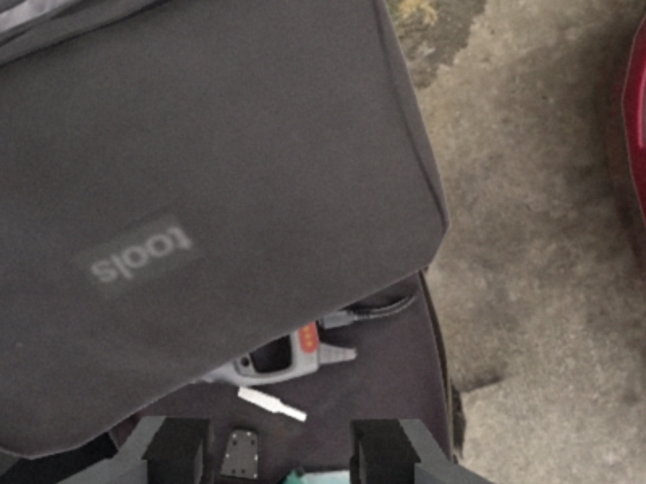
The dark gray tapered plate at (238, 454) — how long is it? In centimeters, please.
4.2 centimetres
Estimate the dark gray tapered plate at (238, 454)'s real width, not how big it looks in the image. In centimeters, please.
2.6 centimetres
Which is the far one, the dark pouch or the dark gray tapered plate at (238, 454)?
the dark gray tapered plate
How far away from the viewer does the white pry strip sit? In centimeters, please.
27.5 centimetres
